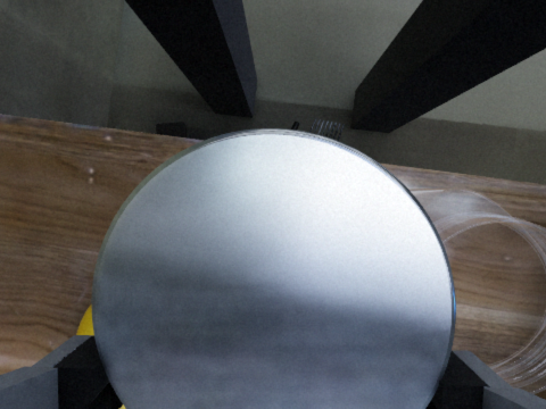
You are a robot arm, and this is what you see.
**Question:** Camera distance of the point at (x=196, y=113)? [cm] Round it. Just the number.
**Answer:** 112

**Question:** Could you estimate how far the point at (x=220, y=206) is from the camera? [cm] Round it. Just the number.
**Answer:** 7

**Question:** How far would I have to move to get from the point at (x=200, y=251) to the point at (x=220, y=206) in a straight line? [cm] Round it. Just the number.
**Answer:** 1

